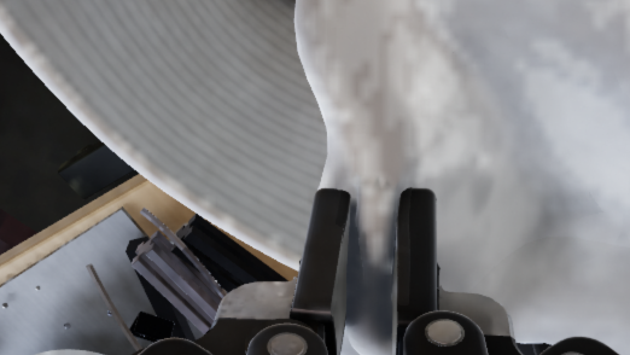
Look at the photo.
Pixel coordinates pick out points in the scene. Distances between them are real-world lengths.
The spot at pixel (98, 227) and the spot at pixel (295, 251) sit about 0.340 metres from each other.
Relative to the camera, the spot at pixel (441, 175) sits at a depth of 0.178 metres.
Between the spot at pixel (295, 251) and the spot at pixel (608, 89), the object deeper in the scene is the spot at pixel (295, 251).
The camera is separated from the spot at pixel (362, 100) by 0.166 metres.
